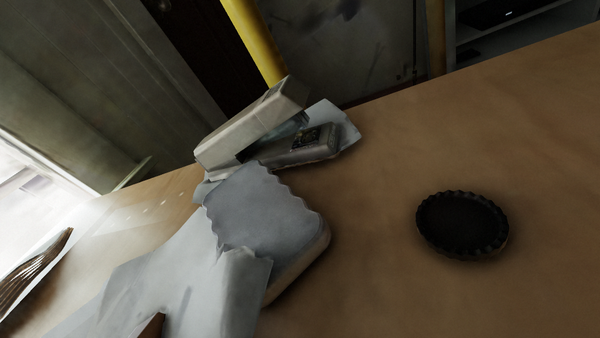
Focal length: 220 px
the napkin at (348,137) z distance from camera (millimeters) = 173
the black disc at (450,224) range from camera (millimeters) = 94
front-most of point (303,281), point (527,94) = point (303,281)
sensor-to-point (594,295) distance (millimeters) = 66
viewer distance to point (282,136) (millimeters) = 181
